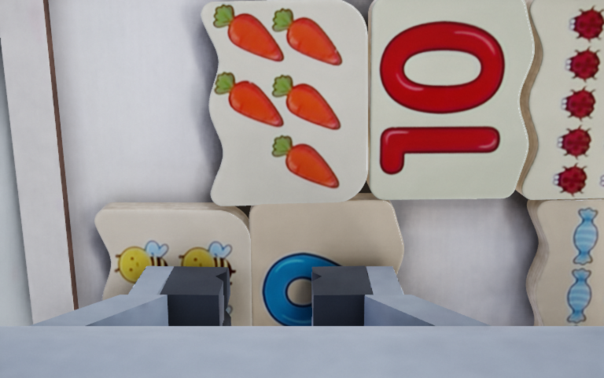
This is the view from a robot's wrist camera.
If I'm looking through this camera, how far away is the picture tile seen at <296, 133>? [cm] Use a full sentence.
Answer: The picture puts the picture tile seen at <296, 133> at a depth of 12.7 cm.
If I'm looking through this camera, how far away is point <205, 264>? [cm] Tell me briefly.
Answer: The picture puts point <205, 264> at a depth of 13.3 cm.
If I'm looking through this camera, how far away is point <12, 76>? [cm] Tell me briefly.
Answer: The picture puts point <12, 76> at a depth of 12.8 cm.
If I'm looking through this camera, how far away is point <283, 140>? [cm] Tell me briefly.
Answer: The picture puts point <283, 140> at a depth of 12.8 cm.
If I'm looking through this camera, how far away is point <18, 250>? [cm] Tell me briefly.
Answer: The picture puts point <18, 250> at a depth of 14.1 cm.
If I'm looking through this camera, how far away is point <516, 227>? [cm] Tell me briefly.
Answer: The picture puts point <516, 227> at a depth of 13.9 cm.
